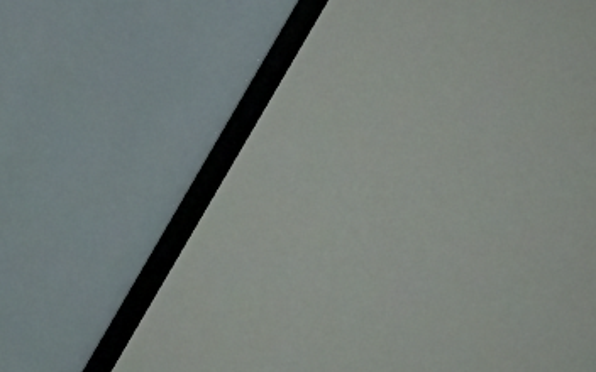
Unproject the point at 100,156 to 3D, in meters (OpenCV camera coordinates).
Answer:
(-0.032, -0.005, 0.693)

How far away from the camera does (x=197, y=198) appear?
68.7cm

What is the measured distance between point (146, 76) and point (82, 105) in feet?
0.045

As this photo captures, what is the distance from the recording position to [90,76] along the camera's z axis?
69.4 cm

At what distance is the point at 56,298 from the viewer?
69.8cm

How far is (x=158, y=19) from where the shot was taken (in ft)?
2.252

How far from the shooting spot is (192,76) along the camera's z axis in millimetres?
683

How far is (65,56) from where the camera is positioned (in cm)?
69.7

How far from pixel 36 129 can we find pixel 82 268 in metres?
0.024

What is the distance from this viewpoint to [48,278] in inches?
27.51

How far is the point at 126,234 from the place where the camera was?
0.690m

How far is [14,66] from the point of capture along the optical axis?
2.306 feet

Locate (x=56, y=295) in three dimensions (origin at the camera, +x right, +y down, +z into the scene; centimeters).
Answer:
(-3.9, 1.8, 69.8)

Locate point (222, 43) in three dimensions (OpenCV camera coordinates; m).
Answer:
(-0.012, -0.022, 0.679)
